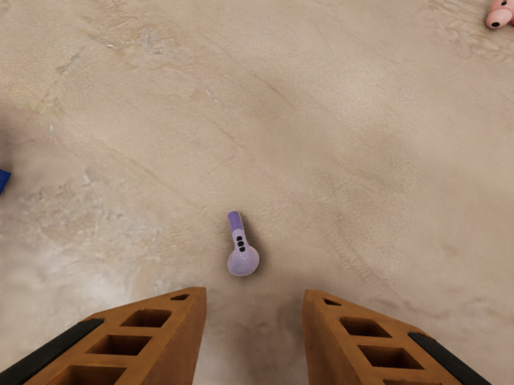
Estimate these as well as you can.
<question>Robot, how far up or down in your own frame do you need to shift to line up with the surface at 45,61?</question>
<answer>Up 9.8 cm</answer>
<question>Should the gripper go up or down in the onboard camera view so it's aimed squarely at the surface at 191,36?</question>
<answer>Up</answer>
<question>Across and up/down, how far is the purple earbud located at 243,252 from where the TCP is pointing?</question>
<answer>Left 0.7 cm, then up 0.4 cm</answer>
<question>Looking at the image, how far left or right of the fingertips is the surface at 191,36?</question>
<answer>Left 4.8 cm</answer>
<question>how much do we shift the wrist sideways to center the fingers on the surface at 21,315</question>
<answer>Left 11.7 cm</answer>
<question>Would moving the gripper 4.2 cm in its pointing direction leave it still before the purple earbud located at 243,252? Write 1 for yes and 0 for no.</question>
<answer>0</answer>
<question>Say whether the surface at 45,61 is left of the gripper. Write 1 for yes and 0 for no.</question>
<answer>1</answer>
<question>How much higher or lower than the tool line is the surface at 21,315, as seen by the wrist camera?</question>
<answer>Down 2.8 cm</answer>
